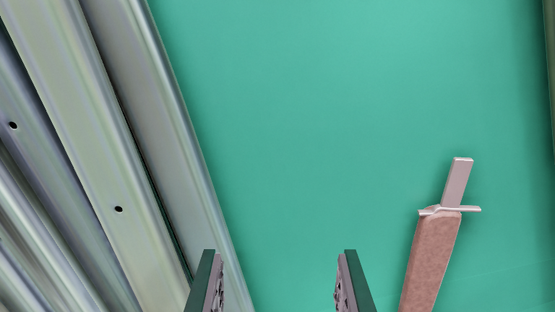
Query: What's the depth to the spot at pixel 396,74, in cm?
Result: about 19 cm
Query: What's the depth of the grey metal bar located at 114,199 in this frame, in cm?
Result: about 18 cm
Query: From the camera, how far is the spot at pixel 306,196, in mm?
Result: about 220 mm
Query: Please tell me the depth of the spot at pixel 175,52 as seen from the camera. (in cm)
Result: about 18 cm
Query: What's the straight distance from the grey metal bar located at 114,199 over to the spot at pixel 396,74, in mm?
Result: about 148 mm
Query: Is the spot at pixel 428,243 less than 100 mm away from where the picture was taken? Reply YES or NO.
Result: NO
